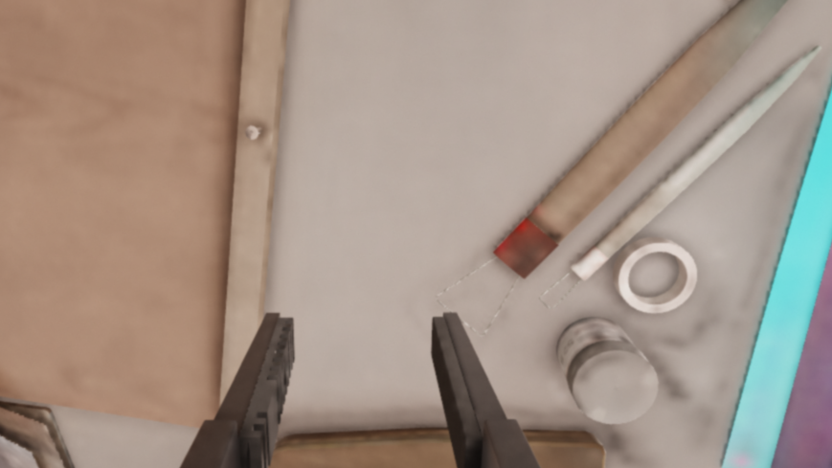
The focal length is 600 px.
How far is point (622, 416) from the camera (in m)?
0.351
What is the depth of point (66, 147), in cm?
39.4
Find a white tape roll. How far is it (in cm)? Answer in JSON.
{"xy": [650, 244], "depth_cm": 36.2}
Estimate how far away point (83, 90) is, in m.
0.382
